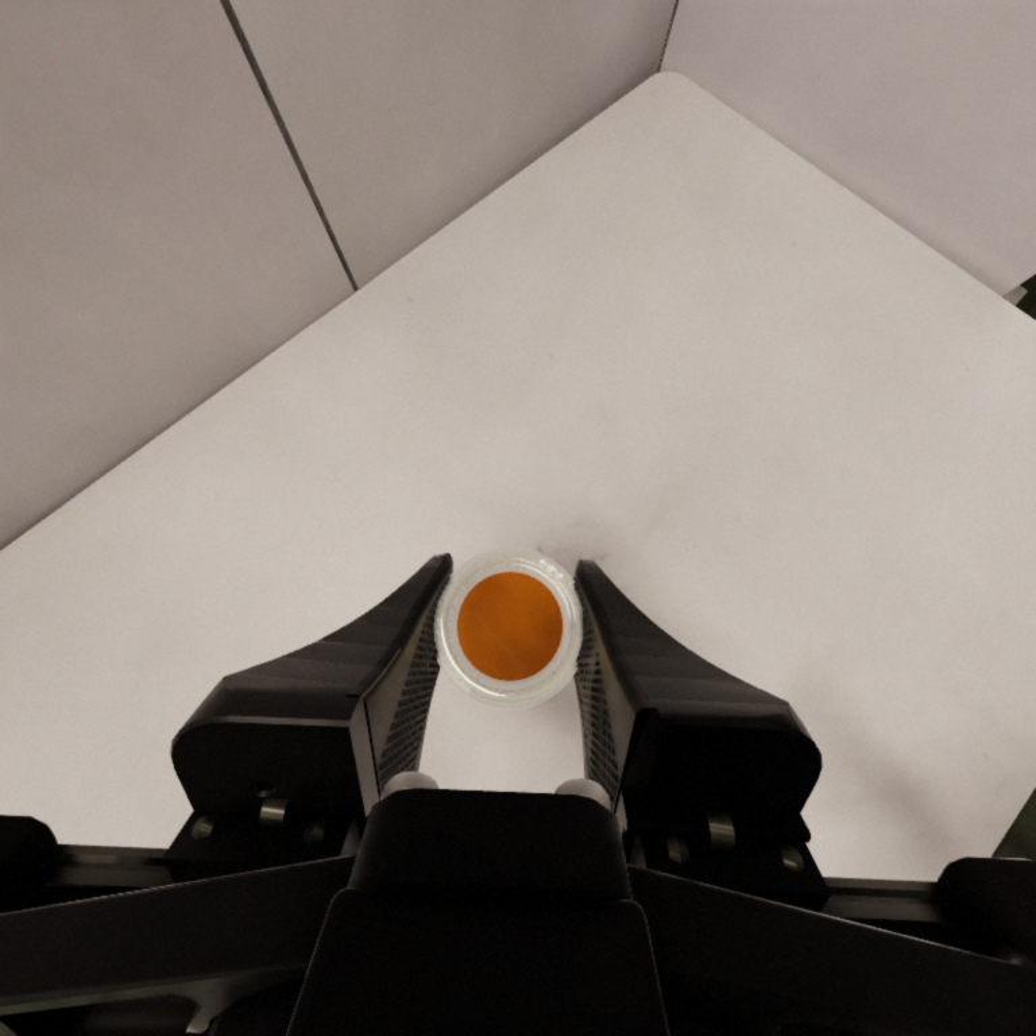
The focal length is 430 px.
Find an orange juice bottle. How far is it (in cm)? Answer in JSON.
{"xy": [479, 640], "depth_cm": 15.0}
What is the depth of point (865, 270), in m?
0.375
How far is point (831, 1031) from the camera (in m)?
0.047
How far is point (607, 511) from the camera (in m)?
0.318
